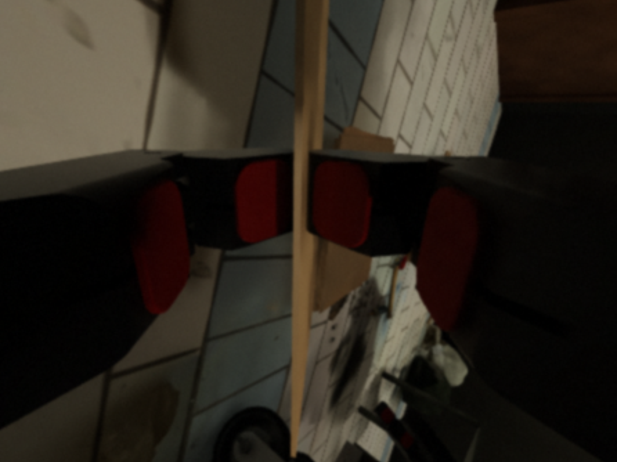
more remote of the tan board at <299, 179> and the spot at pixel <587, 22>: The spot at pixel <587, 22>.
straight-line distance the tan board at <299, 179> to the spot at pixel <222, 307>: 382 millimetres.
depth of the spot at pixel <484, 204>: 64 millimetres.
